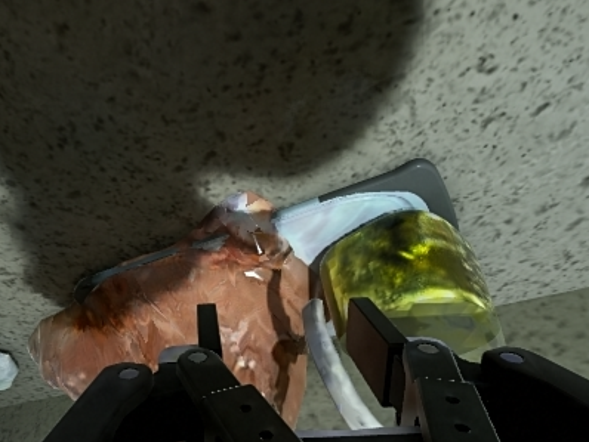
closer one? the surface at (x=398, y=439) / the surface at (x=431, y=189) the surface at (x=398, y=439)
How far does the camera sit from the surface at (x=299, y=432)? 9.4 cm
which one closer to camera, the surface at (x=163, y=296) or the surface at (x=534, y=426)? the surface at (x=534, y=426)
Find the depth of the surface at (x=566, y=129). 31.0 cm
what is distance between the surface at (x=534, y=426) and the surface at (x=431, y=189) 20.5 cm
Tell me how far it is between the surface at (x=477, y=283) and the surface at (x=566, y=129). 10.1 cm
